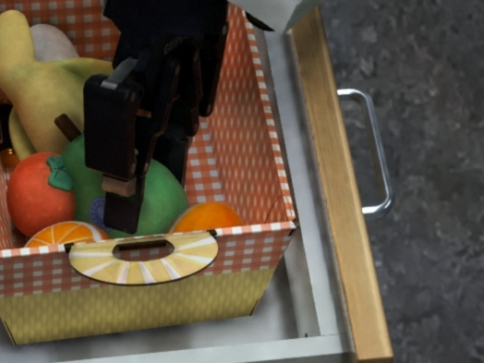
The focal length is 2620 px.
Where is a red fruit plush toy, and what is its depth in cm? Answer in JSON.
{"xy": [38, 187], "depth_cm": 150.8}
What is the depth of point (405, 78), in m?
2.728
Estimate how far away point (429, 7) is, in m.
2.806
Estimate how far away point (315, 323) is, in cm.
140.3
